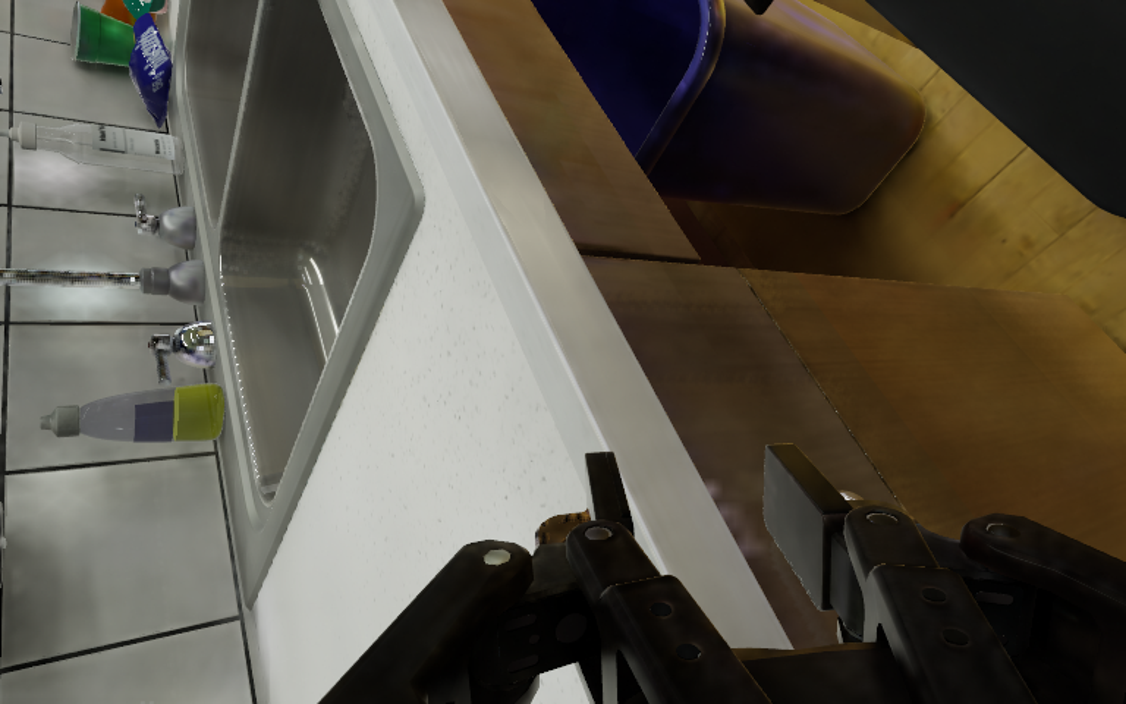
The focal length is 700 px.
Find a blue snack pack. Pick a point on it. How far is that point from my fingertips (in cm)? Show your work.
Where the fingertips would meet: pixel (688, 484), depth ≈ 17.3 cm
Blue snack pack: pixel (154, 75), depth ≈ 107.1 cm
Forward = object depth − fingertip depth = 107.1 − 17.3 = 89.8 cm
Right of the fingertips ≈ -66.0 cm
Down from the fingertips ≈ -45.9 cm
Straight-line distance = √(forward² + right² + down²) = √(89.8² + (-66.0)² + (-45.9)²) = 120.5 cm
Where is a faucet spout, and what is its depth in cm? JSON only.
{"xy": [103, 280], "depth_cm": 81.8}
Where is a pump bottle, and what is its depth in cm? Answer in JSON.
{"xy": [100, 144], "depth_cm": 92.5}
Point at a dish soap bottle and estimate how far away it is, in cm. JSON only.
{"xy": [138, 420], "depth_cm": 73.0}
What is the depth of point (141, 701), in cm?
65.1
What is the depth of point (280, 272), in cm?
86.3
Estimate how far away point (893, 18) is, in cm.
18.9
